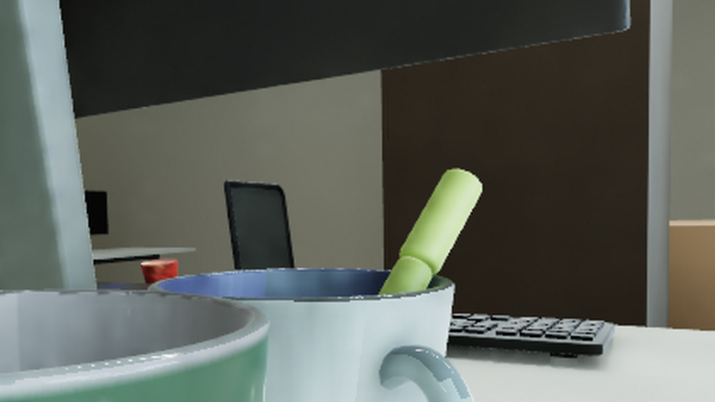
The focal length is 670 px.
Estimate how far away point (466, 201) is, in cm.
24.6
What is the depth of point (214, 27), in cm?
38.7
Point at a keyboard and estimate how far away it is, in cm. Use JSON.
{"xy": [513, 335], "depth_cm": 55.2}
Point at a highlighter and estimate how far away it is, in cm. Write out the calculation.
Pixel: (459, 195)
Edges: (413, 227), (451, 248)
Size in the image = sqrt((451 - 413)^2 + (248 - 227)^2) = 43 px
Actual size: about 1.6 cm
Distance = focal length * actual size / size in the image = 670 * 1.6 / 43 = 24.9 cm
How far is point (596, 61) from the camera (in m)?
1.418
